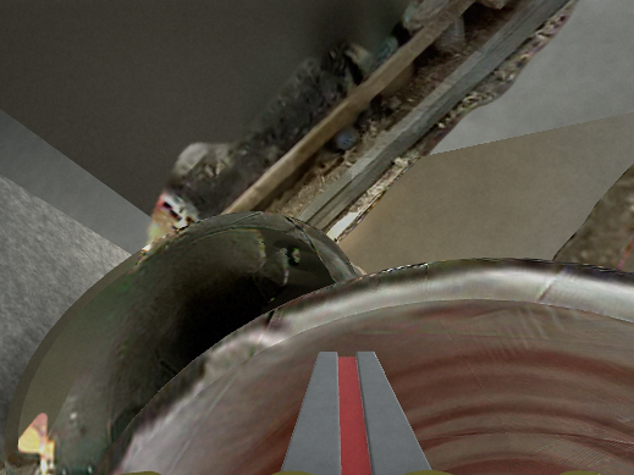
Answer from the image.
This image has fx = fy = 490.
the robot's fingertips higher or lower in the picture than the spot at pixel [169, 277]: lower
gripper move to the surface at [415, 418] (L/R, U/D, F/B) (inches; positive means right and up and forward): [1, -1, 2]
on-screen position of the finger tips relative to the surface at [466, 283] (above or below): below
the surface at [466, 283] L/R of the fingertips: right
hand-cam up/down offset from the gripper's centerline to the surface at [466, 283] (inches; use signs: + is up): 1
